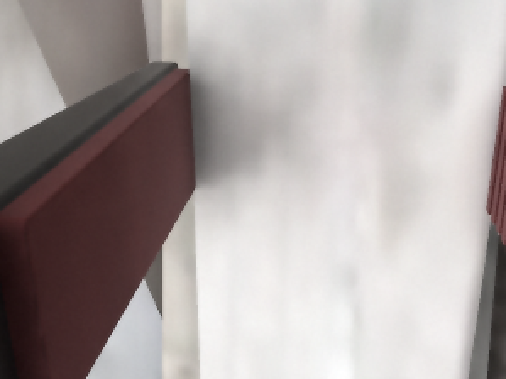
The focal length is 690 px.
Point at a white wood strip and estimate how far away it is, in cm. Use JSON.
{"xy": [324, 53], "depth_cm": 11.1}
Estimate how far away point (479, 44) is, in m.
0.107
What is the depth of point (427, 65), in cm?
10.9
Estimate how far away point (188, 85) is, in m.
0.116
